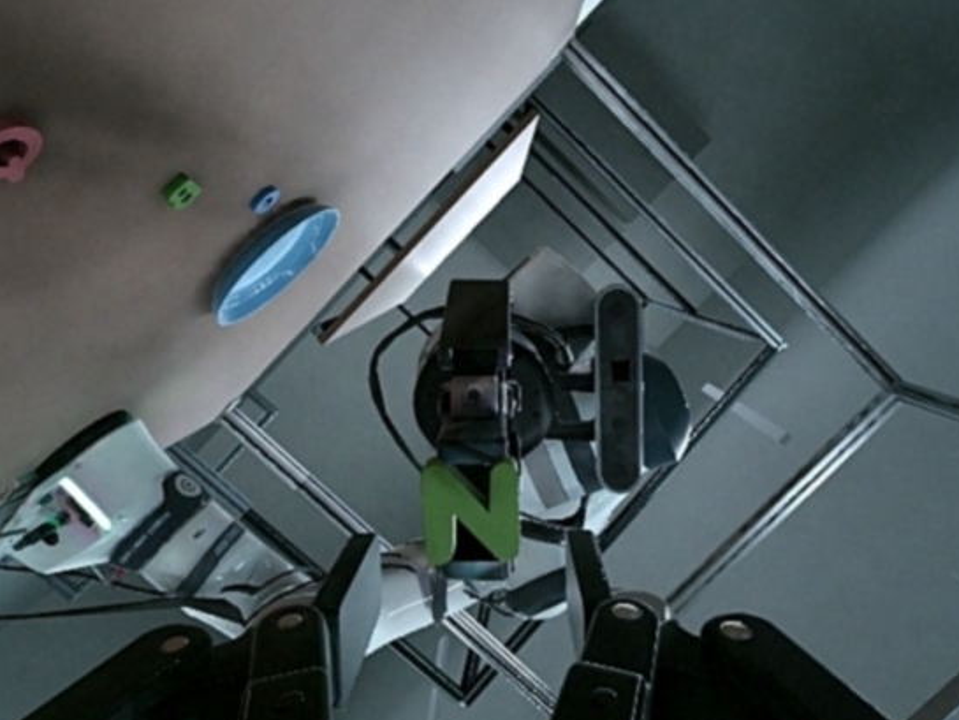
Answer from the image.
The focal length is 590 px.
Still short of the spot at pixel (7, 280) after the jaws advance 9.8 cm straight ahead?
Yes.

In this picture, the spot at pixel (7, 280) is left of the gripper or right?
left

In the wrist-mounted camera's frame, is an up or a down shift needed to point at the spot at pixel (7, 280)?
up

